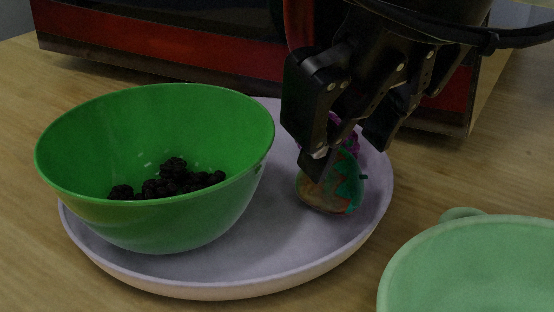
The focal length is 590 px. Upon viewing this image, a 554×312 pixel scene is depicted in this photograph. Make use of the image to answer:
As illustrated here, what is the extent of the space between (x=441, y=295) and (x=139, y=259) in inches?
7.60

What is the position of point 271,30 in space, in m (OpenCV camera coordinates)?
(-0.005, -0.109, 0.515)

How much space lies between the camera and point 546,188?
450 mm

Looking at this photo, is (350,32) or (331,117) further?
(331,117)

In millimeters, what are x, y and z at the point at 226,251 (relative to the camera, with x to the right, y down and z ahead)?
(-34, 64, 396)

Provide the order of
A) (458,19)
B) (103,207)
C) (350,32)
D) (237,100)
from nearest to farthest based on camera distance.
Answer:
(458,19) < (350,32) < (103,207) < (237,100)

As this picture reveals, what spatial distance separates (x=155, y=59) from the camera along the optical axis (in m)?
0.596

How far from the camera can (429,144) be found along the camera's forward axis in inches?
20.12

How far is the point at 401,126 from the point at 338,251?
8.25 inches

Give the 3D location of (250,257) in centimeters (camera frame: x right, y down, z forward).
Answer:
(-1.7, 6.7, 39.0)

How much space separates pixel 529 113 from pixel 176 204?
1.209ft

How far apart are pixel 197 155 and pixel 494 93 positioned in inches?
12.16

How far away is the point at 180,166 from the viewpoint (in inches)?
17.64

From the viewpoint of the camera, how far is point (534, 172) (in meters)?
0.469

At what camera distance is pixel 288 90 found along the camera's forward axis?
31.1 cm

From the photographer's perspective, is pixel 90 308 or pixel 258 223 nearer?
pixel 90 308

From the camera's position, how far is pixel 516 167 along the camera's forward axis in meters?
0.477

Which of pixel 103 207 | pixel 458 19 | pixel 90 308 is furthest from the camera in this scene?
pixel 90 308

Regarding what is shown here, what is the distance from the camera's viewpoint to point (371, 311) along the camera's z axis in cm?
35.1

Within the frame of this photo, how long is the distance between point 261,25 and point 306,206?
0.175 meters

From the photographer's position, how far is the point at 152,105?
0.464 meters

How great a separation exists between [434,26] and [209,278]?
227mm

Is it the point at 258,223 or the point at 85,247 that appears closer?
the point at 85,247
